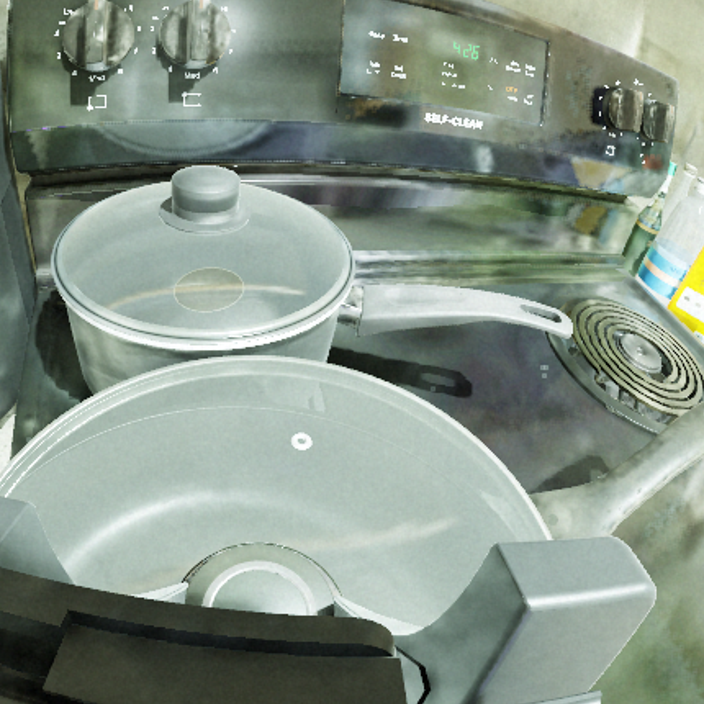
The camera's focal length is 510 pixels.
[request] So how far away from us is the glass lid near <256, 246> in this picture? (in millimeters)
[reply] 280 millimeters.
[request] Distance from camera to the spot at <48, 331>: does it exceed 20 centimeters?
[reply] Yes.
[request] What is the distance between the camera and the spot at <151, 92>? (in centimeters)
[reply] 32.1 centimeters.
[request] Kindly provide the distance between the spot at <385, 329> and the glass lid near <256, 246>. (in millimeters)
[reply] 95 millimeters.
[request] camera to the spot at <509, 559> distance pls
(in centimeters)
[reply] 5.1 centimeters.
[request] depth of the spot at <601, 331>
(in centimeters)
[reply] 51.2 centimeters.
